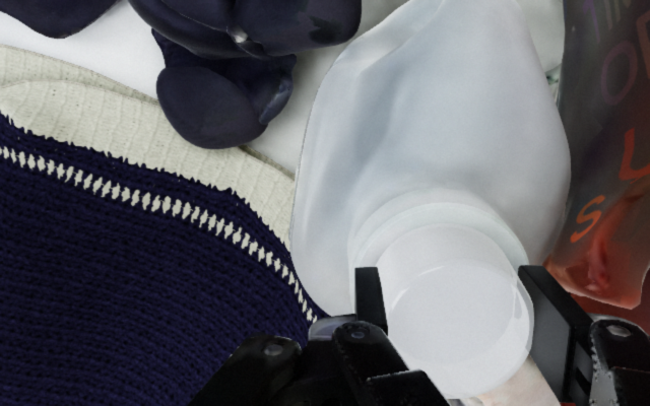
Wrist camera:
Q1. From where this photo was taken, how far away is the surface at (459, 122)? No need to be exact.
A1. roughly 0.20 m

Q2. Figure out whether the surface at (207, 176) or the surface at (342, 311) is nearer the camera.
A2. the surface at (342, 311)

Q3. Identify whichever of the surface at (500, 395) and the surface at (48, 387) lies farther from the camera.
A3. the surface at (48, 387)

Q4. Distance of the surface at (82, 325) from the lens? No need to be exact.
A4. roughly 0.47 m

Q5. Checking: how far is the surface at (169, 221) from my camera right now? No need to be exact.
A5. roughly 0.45 m

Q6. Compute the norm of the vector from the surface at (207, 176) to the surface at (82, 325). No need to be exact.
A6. roughly 0.17 m

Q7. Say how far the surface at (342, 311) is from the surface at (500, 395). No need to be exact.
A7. roughly 0.12 m

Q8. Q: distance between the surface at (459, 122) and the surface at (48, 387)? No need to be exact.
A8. roughly 0.42 m

